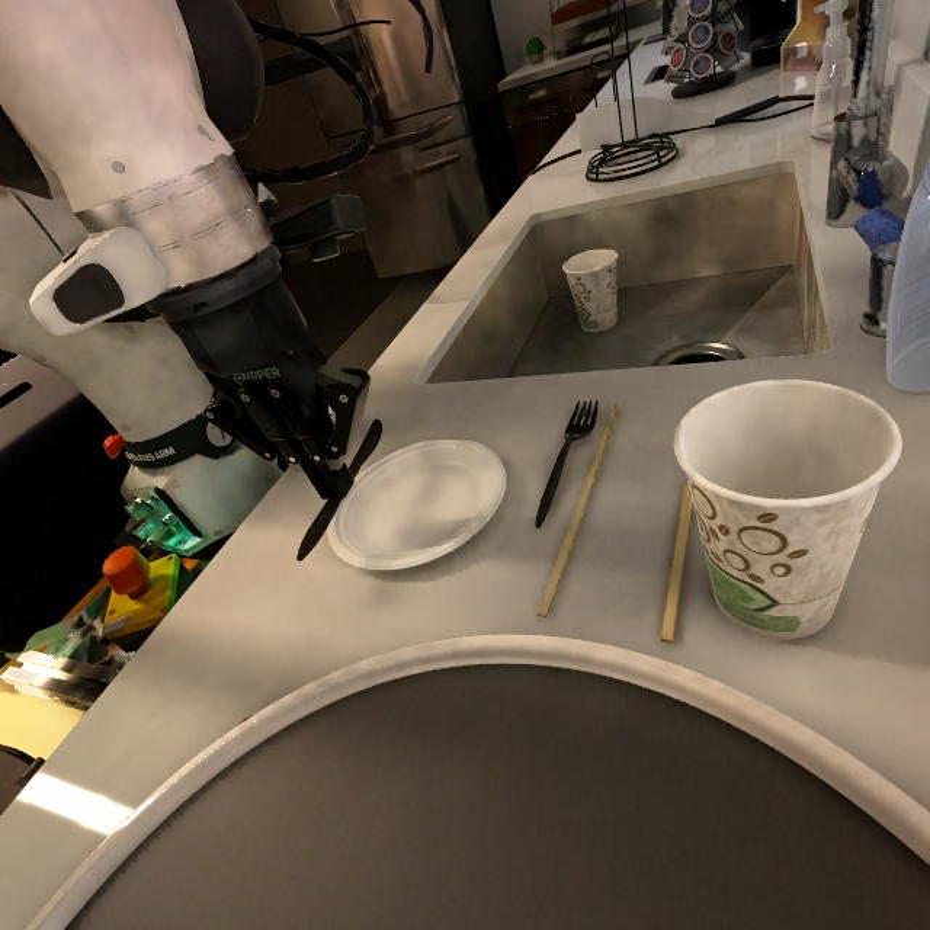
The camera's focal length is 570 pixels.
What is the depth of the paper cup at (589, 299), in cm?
93.4
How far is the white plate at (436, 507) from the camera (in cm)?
45.0
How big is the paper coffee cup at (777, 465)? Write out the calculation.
True size ≈ 12.6 cm
Edges: (718, 605), (814, 380)
Size in pixels = √((814 - 718)² + (605 - 380)²) = 245 px
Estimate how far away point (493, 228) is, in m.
1.023
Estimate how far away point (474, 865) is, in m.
0.240
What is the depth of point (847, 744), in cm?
25.4
